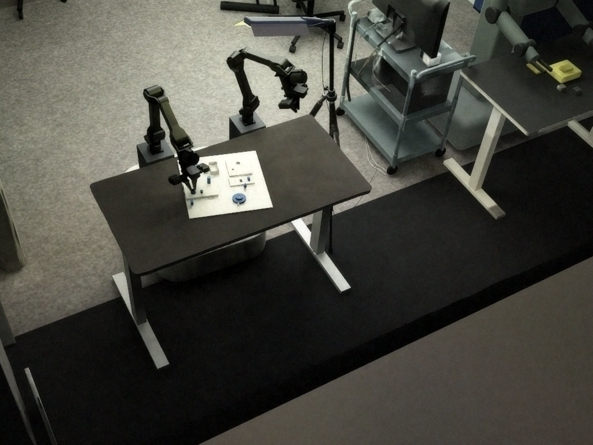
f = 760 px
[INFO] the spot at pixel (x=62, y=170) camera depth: 4.61 m.
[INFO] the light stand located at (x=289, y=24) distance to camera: 3.22 m.
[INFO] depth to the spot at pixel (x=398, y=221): 4.51 m.
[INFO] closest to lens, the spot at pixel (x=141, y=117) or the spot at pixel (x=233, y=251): The spot at pixel (x=233, y=251).
